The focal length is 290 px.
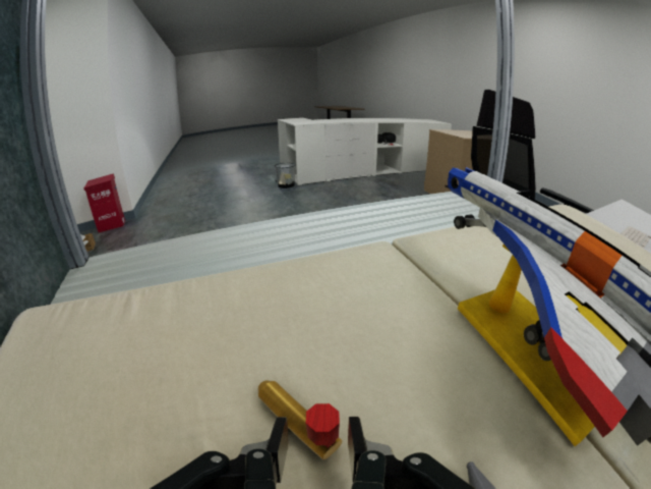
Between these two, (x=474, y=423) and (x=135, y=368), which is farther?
(x=135, y=368)

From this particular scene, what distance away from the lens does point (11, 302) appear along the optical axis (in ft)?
0.844

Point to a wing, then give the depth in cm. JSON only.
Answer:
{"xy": [604, 396], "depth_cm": 8.8}

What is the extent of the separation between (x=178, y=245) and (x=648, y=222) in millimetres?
2057

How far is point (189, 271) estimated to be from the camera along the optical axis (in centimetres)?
45.4

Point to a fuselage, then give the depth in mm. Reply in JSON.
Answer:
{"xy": [626, 290], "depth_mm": 128}

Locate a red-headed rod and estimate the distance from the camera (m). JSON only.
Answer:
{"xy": [320, 417], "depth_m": 0.153}

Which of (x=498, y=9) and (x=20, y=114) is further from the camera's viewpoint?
(x=498, y=9)

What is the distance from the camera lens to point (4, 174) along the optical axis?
10.20 inches

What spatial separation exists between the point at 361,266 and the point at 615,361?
0.313m

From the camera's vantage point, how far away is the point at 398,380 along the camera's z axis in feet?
0.754

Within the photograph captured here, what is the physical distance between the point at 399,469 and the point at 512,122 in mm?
1560

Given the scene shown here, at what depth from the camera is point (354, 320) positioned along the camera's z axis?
0.298m

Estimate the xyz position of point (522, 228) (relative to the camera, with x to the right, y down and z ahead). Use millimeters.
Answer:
(182, -15, 228)

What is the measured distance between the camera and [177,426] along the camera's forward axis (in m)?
0.183

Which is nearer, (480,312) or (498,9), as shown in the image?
(480,312)

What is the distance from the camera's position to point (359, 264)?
39.0 cm

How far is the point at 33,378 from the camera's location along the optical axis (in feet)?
0.600

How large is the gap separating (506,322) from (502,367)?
2.13 inches

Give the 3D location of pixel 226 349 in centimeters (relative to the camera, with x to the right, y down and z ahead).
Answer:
(-9.6, 10.2, 26.0)
